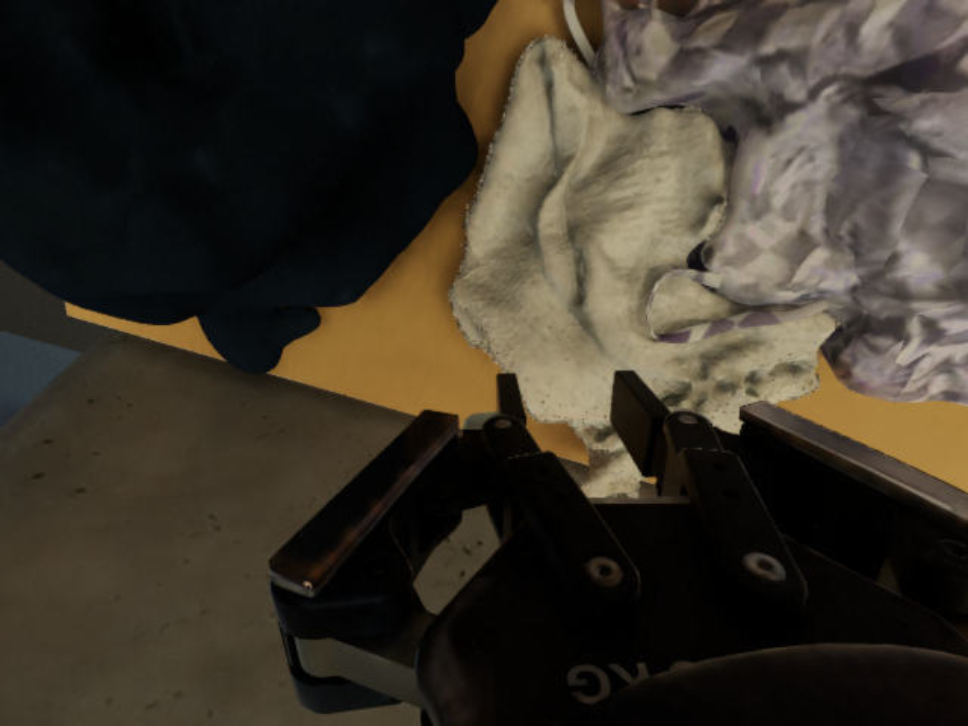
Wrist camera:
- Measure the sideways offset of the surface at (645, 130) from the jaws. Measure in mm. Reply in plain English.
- To be in line with the surface at (645, 130), the fingertips should slide 37 mm right.
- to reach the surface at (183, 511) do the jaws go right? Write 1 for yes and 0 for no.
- 0
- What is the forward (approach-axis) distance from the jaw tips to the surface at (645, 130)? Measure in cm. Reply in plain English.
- Depth-wise, along the approach, the surface at (645, 130) lies in front of the fingers by 5.0 cm.
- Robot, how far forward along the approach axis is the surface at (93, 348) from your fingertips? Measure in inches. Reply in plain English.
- Depth-wise, along the approach, the surface at (93, 348) lies in front of the fingers by 4.9 in.
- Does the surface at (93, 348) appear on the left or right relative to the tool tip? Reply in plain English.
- Relative to the gripper, the surface at (93, 348) is on the left.
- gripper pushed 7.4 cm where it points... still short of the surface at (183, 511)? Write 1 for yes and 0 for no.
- 0
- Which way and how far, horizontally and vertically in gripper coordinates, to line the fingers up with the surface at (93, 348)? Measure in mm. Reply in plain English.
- To center the surface at (93, 348) on the tool axis, the gripper moves 279 mm left and 23 mm down.
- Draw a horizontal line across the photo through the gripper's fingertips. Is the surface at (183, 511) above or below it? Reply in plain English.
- The surface at (183, 511) appears below the gripper's fingertips in the photo.
